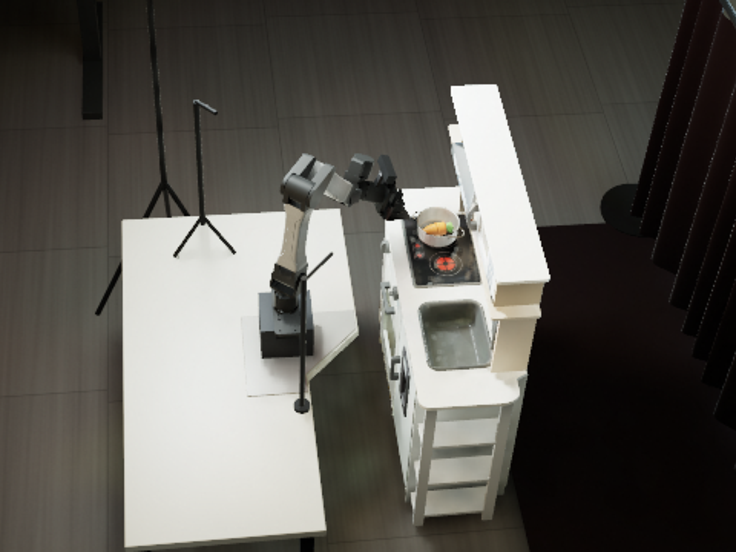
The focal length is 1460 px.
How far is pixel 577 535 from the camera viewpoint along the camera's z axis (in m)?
4.111

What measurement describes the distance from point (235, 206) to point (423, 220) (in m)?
1.028

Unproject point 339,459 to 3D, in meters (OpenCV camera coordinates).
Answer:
(-0.082, 0.533, 4.266)

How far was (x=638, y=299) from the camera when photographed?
15.556 feet

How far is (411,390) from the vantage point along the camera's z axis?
3.893 metres

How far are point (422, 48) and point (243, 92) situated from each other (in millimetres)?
731

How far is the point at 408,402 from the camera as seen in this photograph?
396.7 centimetres

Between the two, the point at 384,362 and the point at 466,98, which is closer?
the point at 466,98

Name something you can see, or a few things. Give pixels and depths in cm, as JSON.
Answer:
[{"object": "pot", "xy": [446, 213], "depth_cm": 413.3}]

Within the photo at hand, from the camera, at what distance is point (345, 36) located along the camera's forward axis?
5631mm

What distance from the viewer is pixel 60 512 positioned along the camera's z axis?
13.460 feet

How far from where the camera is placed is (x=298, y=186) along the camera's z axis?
11.967ft

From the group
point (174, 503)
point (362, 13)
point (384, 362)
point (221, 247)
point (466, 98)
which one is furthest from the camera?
point (362, 13)

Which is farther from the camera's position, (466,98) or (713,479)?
(713,479)

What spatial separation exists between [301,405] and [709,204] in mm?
1432

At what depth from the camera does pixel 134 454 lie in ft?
12.196

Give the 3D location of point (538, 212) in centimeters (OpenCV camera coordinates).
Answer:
(58.6, -21.8, 501.0)

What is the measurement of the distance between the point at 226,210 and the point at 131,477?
1474mm
